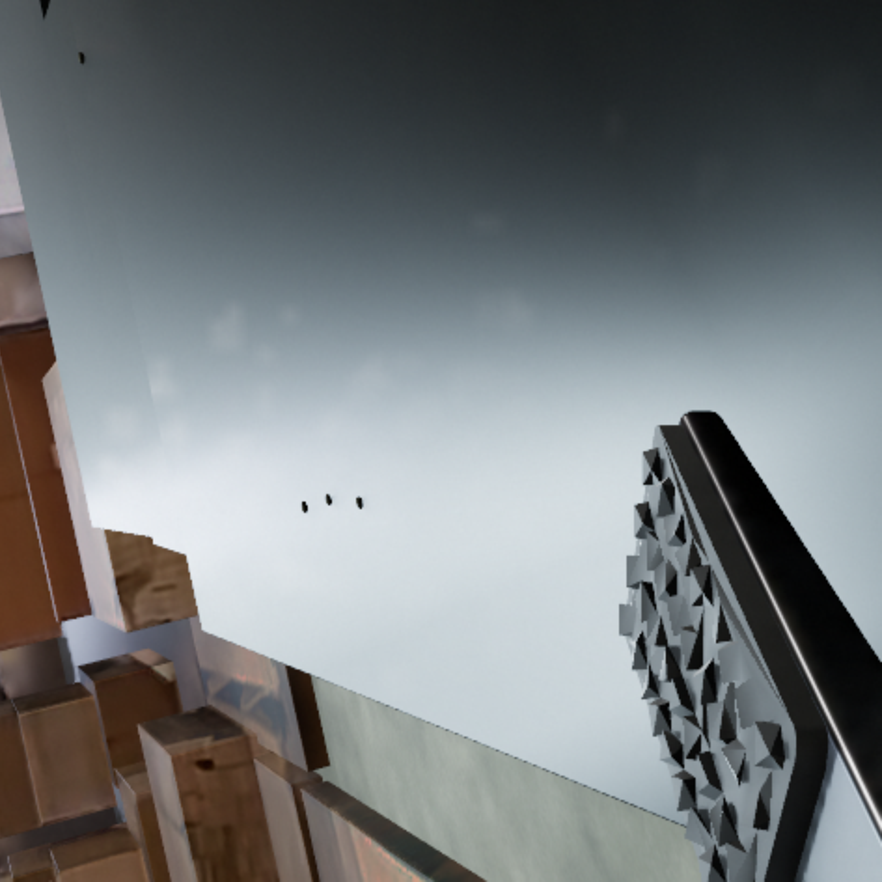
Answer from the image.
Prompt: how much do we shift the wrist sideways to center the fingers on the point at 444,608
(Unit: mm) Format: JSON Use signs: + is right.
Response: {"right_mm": 53}

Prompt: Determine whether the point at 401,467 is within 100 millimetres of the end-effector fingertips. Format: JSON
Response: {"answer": false}

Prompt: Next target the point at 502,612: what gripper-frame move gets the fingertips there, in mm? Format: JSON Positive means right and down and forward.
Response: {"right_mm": 63, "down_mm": 149, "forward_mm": 178}

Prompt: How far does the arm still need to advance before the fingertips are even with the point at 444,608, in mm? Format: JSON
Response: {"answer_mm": 211}

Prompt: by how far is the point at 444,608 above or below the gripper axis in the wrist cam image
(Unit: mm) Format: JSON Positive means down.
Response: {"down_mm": 173}

